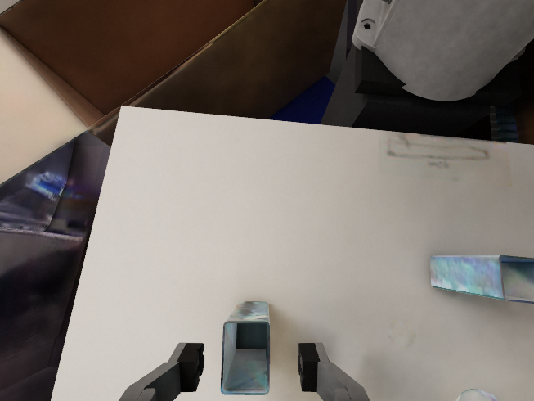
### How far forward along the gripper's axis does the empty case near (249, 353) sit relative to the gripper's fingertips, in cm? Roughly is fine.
In the gripper's forward direction, the gap from the tips to the empty case near (249, 353) measures 5 cm.

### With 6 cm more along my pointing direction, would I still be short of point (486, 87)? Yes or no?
yes

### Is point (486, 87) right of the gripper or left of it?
Compared with the jaws, point (486, 87) is off to the right.

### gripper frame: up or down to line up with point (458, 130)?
In the gripper frame, the vertical direction toward point (458, 130) is up.

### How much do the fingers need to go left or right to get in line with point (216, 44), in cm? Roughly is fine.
To line the gripper up with point (216, 44), it needs to move 8 cm to the left.

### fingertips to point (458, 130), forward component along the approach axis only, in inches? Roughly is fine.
The approach depth from the fingertips to point (458, 130) is about 7 in.

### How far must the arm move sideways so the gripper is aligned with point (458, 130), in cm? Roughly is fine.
The side-to-side move that centers the gripper on point (458, 130) is 26 cm to the right.

